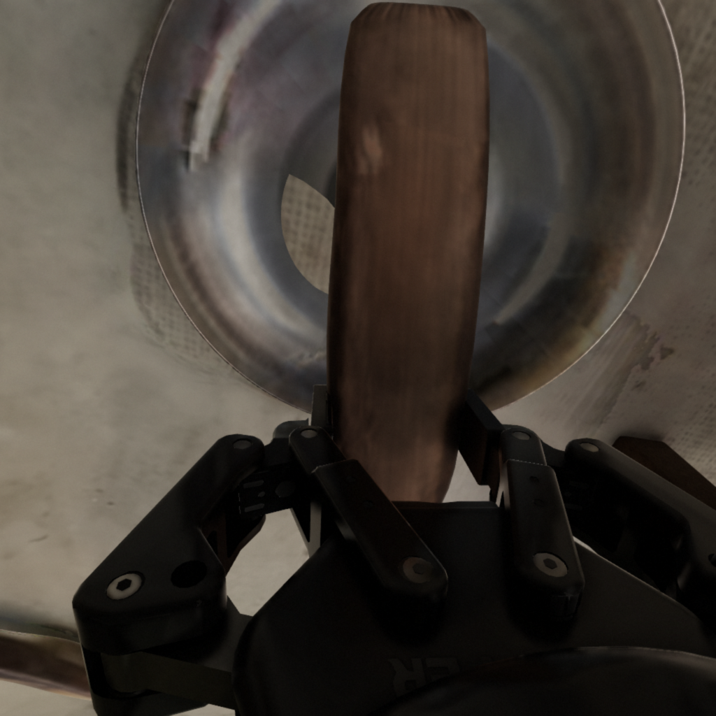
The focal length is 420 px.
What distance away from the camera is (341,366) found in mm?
148

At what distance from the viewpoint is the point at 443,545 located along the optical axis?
87 millimetres

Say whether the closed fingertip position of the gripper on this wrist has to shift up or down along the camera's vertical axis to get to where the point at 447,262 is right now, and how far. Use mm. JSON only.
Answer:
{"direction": "up", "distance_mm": 51}

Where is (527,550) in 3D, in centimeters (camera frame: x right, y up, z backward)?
(3.2, -3.6, -7.8)

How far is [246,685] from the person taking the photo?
0.202ft

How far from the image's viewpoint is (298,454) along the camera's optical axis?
114mm

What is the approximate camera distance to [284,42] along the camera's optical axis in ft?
0.643

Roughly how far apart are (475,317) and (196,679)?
124mm

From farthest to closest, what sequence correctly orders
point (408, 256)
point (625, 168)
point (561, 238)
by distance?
1. point (561, 238)
2. point (625, 168)
3. point (408, 256)

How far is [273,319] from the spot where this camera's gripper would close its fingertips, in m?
0.120

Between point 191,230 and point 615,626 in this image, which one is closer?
point 615,626

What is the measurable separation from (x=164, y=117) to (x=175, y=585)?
20.5 centimetres

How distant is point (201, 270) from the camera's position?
23.9cm

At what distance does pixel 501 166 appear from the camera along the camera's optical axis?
22.3cm

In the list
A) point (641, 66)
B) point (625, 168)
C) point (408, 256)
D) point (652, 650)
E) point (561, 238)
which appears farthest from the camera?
point (561, 238)

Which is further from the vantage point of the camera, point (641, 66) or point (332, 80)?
point (332, 80)

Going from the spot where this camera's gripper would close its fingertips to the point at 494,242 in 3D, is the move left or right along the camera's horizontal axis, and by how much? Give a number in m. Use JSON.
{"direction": "right", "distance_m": 0.065}

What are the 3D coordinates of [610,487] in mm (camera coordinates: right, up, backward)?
(76, -39, -126)

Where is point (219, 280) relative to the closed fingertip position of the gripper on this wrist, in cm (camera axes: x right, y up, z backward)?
(-9.6, 6.5, -7.1)

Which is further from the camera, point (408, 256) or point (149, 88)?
point (149, 88)

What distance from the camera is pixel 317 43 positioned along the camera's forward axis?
0.198 metres

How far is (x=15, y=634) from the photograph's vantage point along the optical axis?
0.417 meters

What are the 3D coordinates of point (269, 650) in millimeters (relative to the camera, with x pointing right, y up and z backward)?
(-14, -45, -64)

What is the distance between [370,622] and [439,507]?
0.119 ft

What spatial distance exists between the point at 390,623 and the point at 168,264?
0.689 feet

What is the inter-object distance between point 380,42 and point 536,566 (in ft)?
0.448

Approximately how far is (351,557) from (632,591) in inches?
2.10
